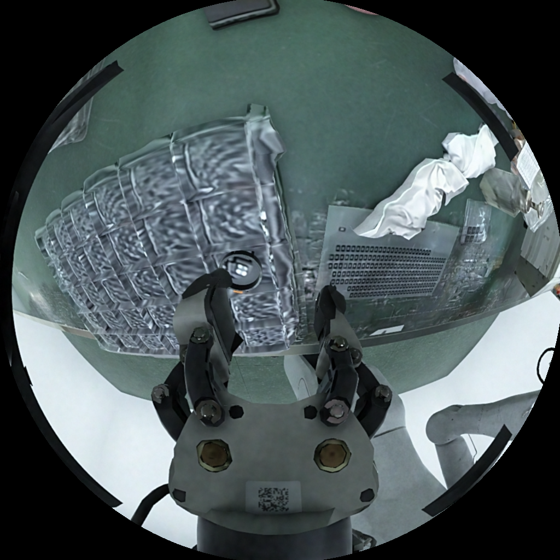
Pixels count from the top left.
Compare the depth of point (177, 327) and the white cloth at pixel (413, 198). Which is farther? the white cloth at pixel (413, 198)
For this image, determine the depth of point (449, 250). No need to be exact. about 23 cm
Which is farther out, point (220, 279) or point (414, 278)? point (414, 278)
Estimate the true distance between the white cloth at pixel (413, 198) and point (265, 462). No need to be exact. about 26 cm
